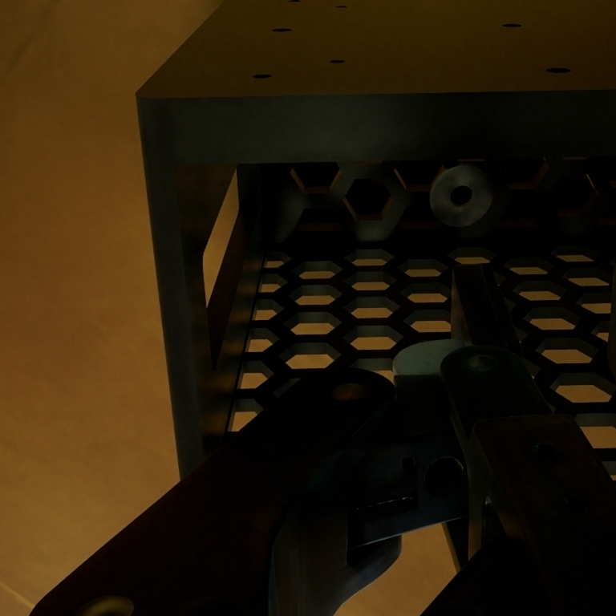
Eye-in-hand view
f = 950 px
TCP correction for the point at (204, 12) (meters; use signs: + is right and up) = (-0.078, 0.038)
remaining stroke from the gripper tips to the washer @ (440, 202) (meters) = 0.109
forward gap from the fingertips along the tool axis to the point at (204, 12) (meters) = 0.119
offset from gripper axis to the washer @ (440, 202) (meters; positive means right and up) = (-0.010, -0.015)
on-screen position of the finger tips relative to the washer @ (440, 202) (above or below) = below
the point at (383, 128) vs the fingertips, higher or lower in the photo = higher
